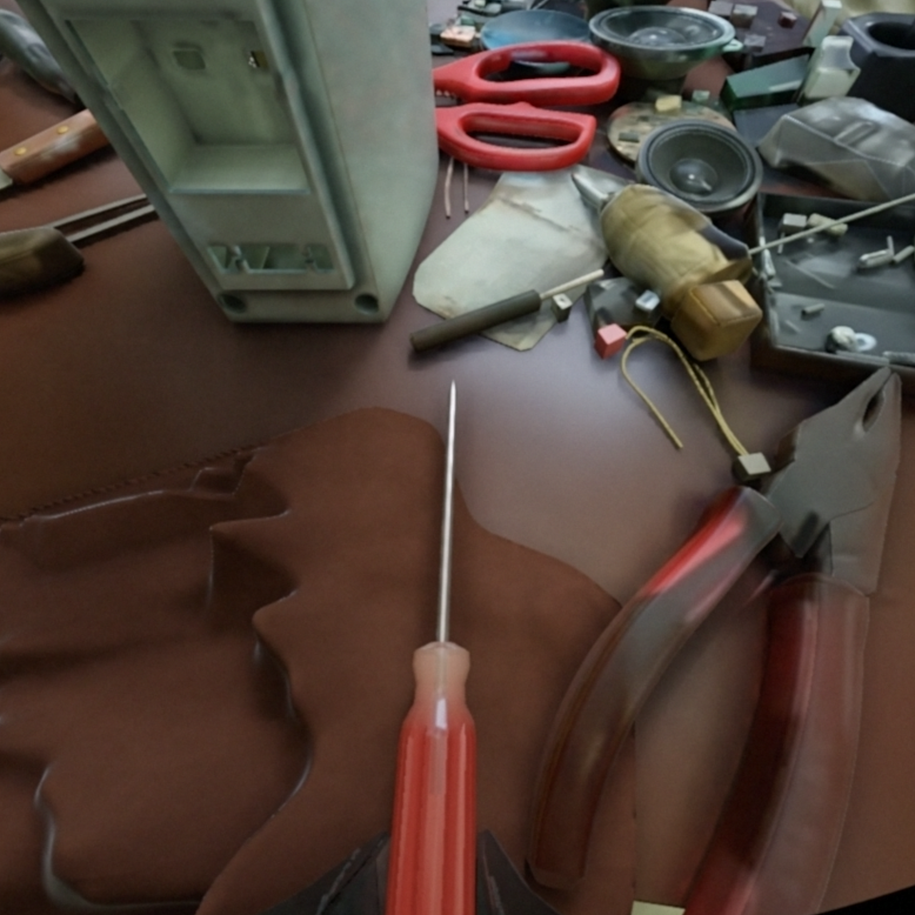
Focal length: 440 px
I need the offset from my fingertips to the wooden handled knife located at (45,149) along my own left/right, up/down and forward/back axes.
209 millimetres left / 202 millimetres up / 170 millimetres forward
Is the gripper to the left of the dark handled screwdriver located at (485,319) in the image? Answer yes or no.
Yes
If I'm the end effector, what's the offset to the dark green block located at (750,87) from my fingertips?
167 millimetres right / 254 millimetres up / 215 millimetres forward
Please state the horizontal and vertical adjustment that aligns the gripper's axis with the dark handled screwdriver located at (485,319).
12 millimetres right / 113 millimetres up
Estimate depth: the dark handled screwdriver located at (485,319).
175 millimetres
